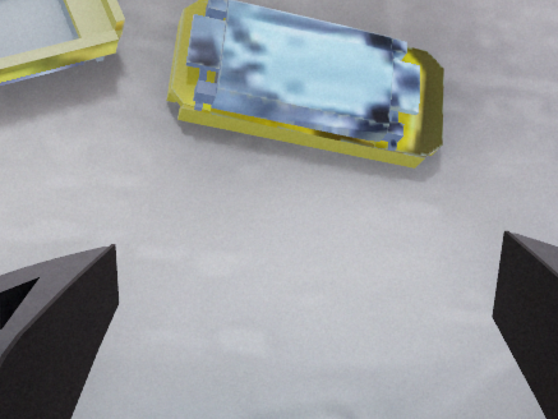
Along where the gripper points, the separation between its tips and pixel (416, 123) is 6.8cm.
To line up with pixel (416, 123), the gripper must shift right.
